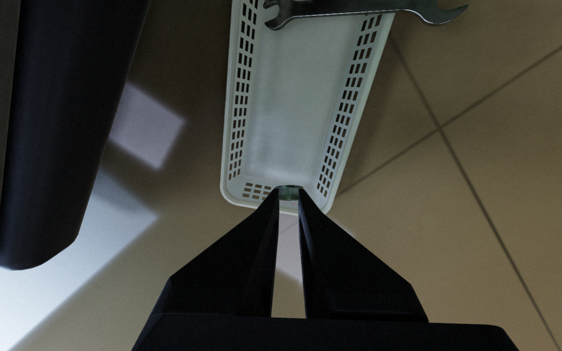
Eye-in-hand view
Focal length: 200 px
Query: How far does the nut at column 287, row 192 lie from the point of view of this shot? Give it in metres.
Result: 0.110 m.
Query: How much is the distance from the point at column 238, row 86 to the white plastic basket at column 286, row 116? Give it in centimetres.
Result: 6.5 cm.
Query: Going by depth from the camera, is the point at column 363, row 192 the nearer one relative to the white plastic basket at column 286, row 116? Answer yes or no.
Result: No.
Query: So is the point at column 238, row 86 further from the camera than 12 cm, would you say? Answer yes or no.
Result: Yes.
